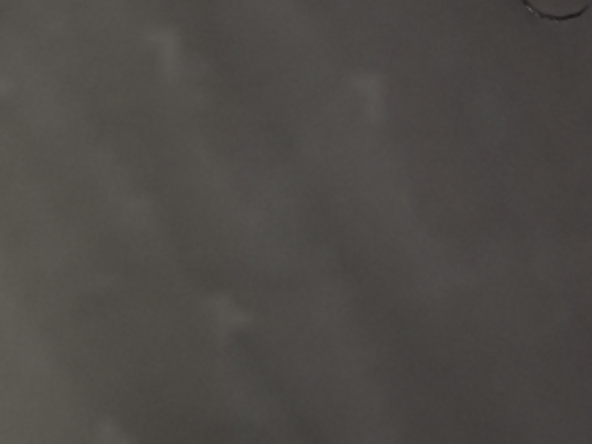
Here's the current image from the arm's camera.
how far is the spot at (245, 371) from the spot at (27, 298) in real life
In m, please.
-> 0.018 m
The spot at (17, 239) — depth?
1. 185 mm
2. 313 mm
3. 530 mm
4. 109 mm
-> 4
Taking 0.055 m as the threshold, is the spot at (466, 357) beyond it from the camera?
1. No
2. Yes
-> 2
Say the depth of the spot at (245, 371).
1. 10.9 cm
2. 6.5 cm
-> 1
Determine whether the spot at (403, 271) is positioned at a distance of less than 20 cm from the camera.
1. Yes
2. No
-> 1
